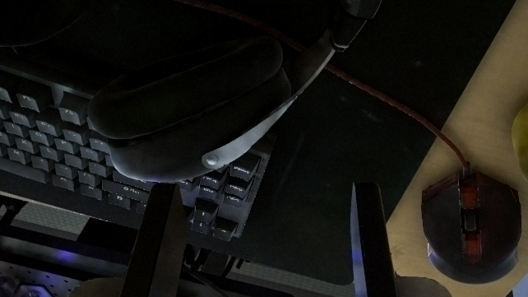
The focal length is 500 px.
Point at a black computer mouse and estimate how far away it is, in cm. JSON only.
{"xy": [475, 229], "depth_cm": 34.8}
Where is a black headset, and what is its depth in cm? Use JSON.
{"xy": [163, 132], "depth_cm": 24.2}
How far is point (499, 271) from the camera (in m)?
0.366
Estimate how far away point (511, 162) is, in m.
0.338
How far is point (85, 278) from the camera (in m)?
0.648
